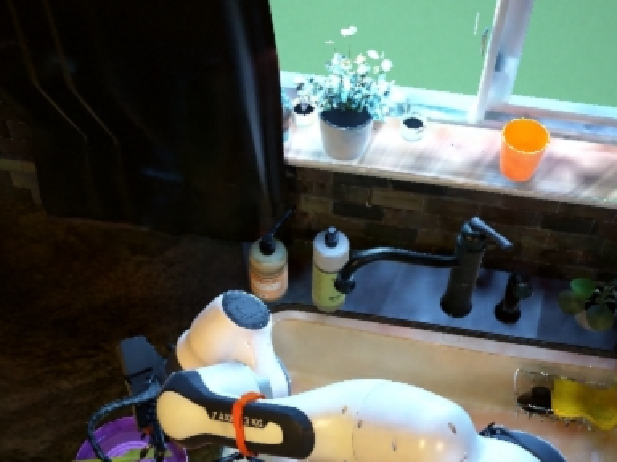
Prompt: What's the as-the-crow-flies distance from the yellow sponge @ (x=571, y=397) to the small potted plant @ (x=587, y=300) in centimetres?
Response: 18cm

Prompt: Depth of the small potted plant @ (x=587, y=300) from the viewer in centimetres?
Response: 171cm

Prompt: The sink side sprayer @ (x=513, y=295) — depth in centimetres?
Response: 173cm

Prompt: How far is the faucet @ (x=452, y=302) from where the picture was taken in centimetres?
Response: 176cm

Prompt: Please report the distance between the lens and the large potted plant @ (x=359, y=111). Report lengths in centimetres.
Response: 156cm

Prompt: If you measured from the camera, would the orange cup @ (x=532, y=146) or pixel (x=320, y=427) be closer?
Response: pixel (x=320, y=427)

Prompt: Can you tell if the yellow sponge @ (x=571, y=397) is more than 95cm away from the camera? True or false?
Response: true

